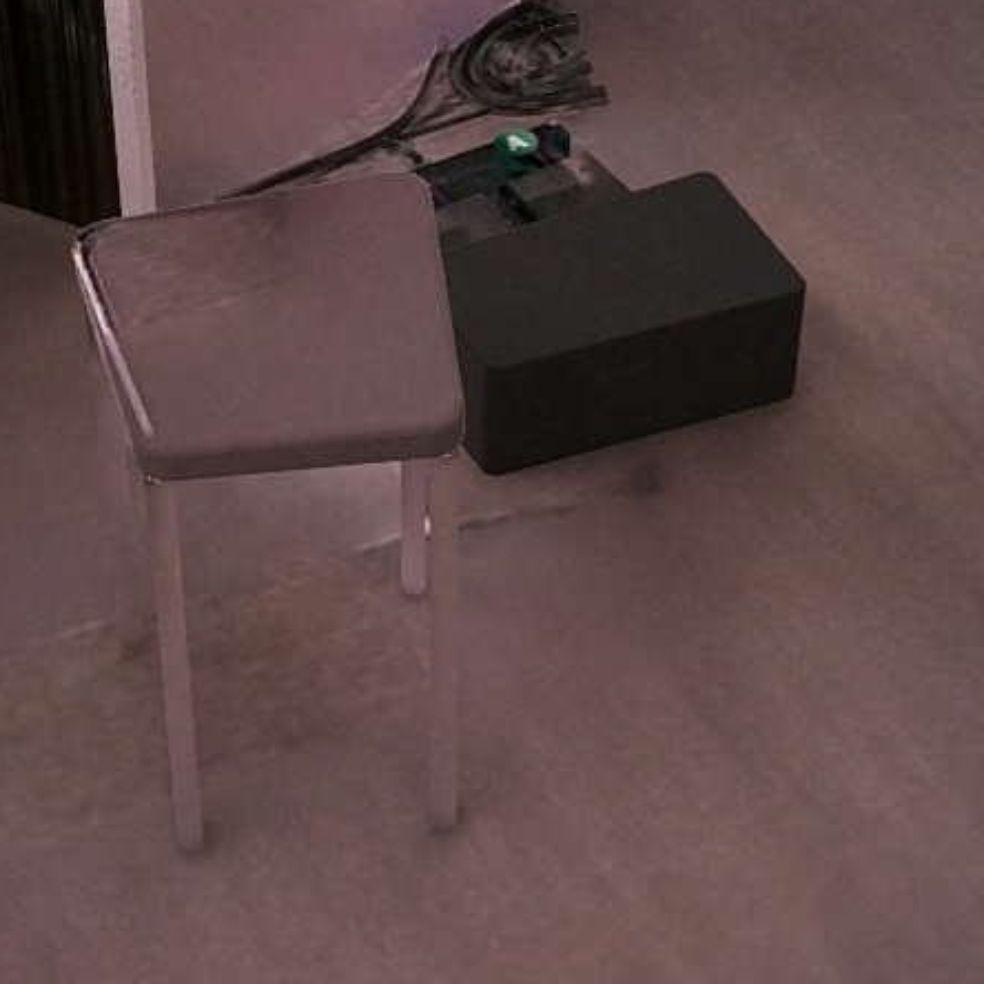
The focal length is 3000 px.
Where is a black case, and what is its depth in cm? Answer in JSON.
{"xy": [643, 326], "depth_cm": 258.3}
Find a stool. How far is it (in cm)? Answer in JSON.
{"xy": [216, 353], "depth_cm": 210.6}
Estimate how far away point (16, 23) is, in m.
2.778
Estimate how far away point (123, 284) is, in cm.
216.5
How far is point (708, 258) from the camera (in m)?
2.648
